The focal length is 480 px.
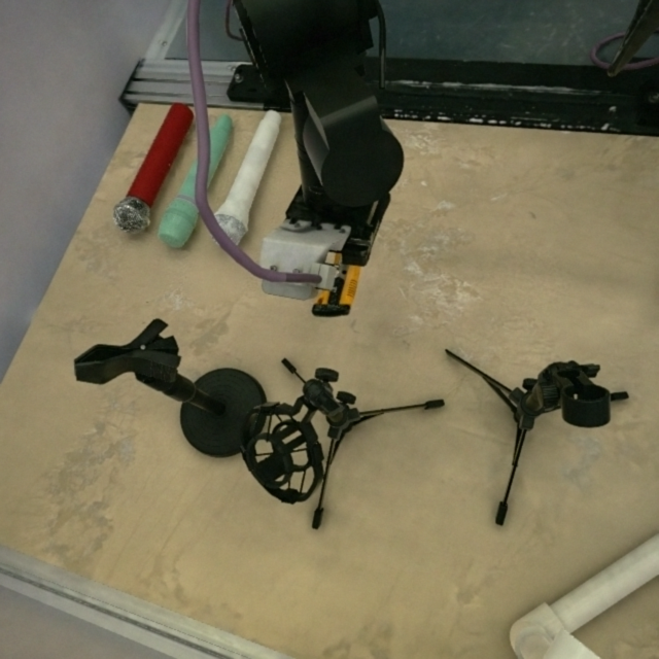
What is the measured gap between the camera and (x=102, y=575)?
1.838ft

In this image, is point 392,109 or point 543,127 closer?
point 543,127

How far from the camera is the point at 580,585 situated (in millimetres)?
470

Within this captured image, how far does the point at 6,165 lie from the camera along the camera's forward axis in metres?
0.663

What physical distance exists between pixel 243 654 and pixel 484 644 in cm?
25.2

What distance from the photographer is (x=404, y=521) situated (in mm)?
520

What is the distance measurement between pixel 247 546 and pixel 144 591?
12.8 cm

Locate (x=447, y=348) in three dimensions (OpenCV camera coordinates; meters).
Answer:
(0.142, 0.023, 0.580)

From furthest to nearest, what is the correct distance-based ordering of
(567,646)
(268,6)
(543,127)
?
1. (543,127)
2. (567,646)
3. (268,6)

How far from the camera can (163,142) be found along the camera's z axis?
739 mm

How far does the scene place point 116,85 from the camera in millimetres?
838

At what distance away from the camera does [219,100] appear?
2.630 ft

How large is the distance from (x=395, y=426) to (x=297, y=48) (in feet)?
1.297

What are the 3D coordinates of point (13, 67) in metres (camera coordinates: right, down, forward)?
(-0.428, -0.355, 0.653)

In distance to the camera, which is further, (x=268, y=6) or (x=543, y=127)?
(x=543, y=127)

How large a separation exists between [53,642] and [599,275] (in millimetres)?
719

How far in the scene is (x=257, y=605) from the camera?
1.698 ft
